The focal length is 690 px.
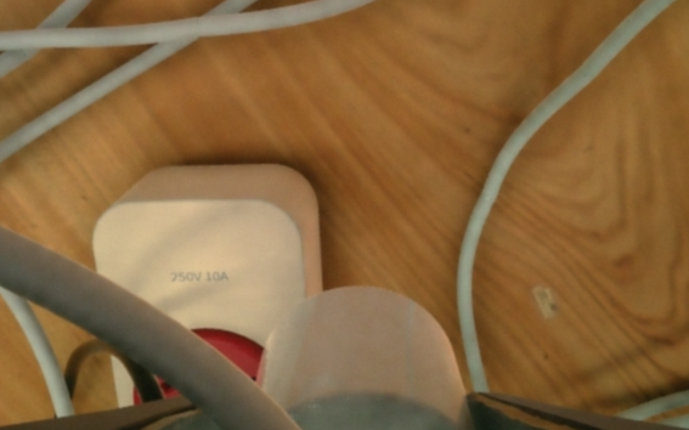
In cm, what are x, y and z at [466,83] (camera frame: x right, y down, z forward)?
(2.8, -3.1, 16.2)

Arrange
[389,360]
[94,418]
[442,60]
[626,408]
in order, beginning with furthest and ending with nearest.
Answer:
[626,408]
[442,60]
[389,360]
[94,418]

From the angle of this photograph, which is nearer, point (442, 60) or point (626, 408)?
point (442, 60)

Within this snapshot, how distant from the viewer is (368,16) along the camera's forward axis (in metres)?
0.16

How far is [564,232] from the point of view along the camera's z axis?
6.78 inches

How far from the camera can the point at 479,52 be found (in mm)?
160

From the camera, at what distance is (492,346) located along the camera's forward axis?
18.3 centimetres

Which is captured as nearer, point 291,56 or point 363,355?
point 363,355

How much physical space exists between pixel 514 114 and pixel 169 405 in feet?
0.38

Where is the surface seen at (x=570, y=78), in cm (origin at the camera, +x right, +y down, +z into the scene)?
(4.6, -2.8, 14.2)

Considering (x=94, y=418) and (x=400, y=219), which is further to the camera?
(x=400, y=219)

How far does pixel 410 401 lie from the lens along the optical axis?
0.09 metres

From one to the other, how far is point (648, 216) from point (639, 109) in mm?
27

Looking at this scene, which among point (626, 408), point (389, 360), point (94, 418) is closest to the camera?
point (94, 418)

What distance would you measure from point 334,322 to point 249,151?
0.07m

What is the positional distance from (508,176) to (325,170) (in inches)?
1.76

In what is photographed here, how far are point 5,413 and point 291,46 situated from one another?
133 millimetres

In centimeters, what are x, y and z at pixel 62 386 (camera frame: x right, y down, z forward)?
(-6.4, 3.9, 15.8)

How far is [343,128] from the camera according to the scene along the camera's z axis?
0.549 ft

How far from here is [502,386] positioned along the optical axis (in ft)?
0.61

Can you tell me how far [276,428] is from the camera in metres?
0.05

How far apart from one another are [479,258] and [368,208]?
3.1 centimetres

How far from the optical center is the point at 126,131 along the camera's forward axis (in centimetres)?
17.1
